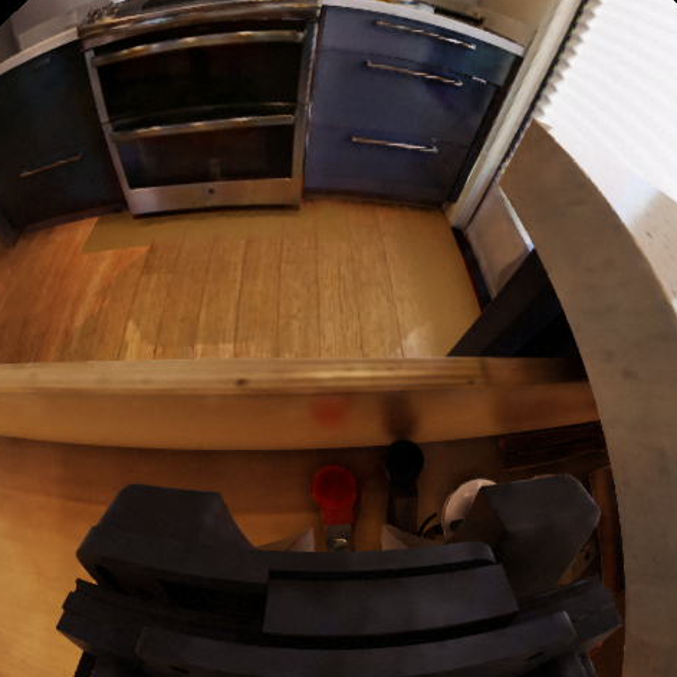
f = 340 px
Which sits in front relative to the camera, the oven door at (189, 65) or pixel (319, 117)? the oven door at (189, 65)
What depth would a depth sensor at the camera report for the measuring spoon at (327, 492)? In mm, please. 162 mm
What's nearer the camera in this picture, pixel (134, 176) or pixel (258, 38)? pixel (258, 38)
